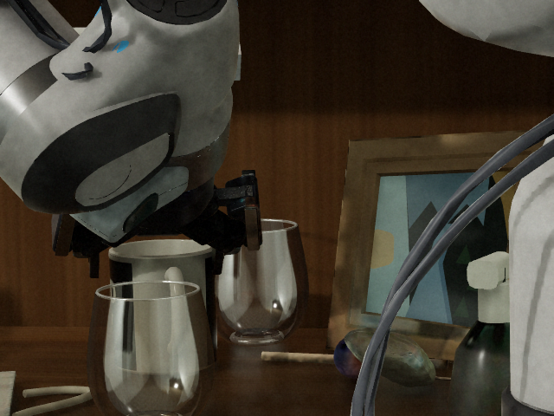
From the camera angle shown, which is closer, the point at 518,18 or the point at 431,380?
the point at 518,18

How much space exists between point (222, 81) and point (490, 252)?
338 mm

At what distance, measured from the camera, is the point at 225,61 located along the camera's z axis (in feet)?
4.084

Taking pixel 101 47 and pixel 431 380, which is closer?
pixel 101 47

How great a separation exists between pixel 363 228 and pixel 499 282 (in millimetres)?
304

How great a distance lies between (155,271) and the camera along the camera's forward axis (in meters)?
1.485

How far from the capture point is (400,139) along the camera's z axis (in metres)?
1.562

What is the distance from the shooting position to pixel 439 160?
5.060ft

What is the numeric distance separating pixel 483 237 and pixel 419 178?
2.92 inches

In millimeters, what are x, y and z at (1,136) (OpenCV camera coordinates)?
(-165, -43, 1209)

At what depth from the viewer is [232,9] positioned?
122.6 cm

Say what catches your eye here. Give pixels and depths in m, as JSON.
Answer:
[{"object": "stemless glass", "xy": [169, 337], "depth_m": 1.300}, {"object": "pale stick", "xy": [330, 358], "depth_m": 1.520}]

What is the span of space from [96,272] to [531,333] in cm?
73.5

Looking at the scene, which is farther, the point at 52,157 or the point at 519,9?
the point at 52,157

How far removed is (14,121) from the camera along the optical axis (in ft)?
3.943

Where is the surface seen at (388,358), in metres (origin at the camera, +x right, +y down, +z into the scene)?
(0.076, 0.103, 1.387)

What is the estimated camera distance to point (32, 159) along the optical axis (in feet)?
3.927

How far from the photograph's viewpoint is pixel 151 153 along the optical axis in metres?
1.236
